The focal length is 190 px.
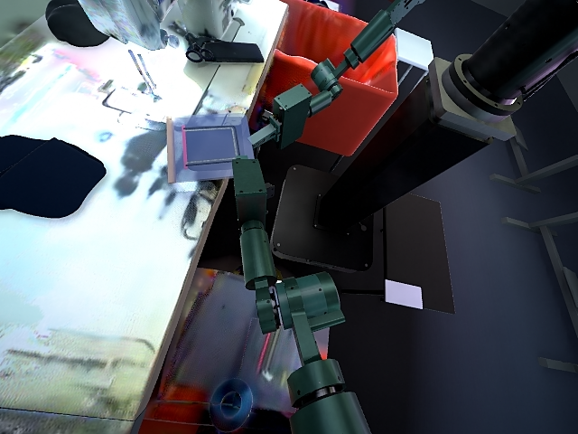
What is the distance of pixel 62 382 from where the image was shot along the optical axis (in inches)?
11.28

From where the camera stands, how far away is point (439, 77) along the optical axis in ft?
1.136

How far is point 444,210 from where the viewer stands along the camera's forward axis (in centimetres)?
161.3

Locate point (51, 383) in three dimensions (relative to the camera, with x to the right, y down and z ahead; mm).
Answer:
(-349, 245, 284)

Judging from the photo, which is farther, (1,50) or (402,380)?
(402,380)

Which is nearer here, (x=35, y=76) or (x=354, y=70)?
(x=35, y=76)

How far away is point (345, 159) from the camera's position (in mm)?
1577

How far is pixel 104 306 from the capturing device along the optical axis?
327 millimetres

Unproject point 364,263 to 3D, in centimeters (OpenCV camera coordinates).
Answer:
(34.2, 21.1, 87.5)

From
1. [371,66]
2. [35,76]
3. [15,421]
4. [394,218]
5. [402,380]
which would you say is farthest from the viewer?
[402,380]

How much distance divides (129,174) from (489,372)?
2.085 meters

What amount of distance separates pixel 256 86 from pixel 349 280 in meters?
1.140

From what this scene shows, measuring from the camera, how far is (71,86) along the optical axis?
17.91 inches

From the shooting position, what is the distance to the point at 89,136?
0.423 meters

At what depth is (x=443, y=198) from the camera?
1658 mm

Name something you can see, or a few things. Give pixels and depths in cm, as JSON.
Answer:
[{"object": "small white rectangle", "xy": [403, 293], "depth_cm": 79.0}, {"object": "translucent sheet", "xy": [216, 136], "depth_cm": 47.3}, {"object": "scissors", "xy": [191, 39], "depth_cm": 57.1}]

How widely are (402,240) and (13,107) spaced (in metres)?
1.255

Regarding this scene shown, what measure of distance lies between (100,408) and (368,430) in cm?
38.7
